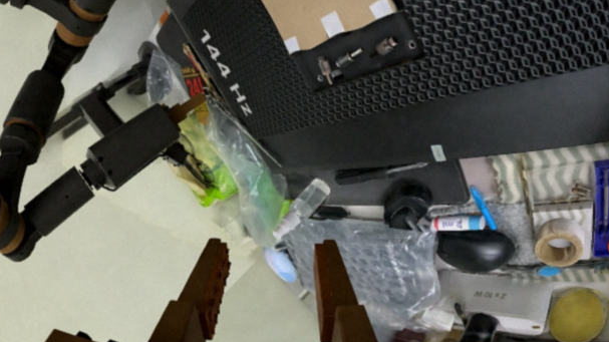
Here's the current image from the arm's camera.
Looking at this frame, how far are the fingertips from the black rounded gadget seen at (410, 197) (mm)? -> 262
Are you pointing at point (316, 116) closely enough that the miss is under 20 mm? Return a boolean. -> False
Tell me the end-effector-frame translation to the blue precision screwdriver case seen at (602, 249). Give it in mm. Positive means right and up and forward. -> [331, -93, 65]
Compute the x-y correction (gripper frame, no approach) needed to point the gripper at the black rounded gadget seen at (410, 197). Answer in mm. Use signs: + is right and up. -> [141, -84]
